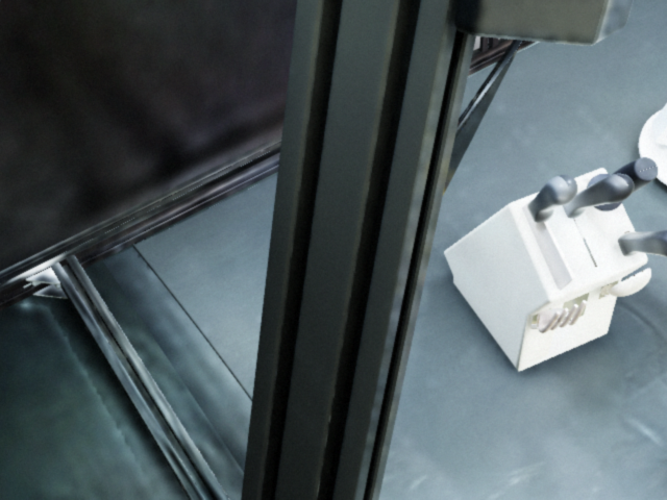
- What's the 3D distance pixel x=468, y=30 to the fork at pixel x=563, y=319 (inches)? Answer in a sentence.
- Measured in 3D, the distance from pixel x=468, y=30 to the fork at pixel x=563, y=319 is 14.0 inches.
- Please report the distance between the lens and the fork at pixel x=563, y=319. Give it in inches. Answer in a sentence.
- Seen from the camera, the fork at pixel x=563, y=319 lies at a depth of 20.4 inches.
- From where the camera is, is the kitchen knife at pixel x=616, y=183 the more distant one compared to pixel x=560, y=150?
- Nope
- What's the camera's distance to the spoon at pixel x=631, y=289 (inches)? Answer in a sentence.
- In this image, the depth of the spoon at pixel x=631, y=289 is roughly 21.0 inches.
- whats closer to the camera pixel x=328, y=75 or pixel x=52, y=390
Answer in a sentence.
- Comparing how far pixel x=328, y=75 and pixel x=52, y=390 are from the camera, the nearer is pixel x=328, y=75.
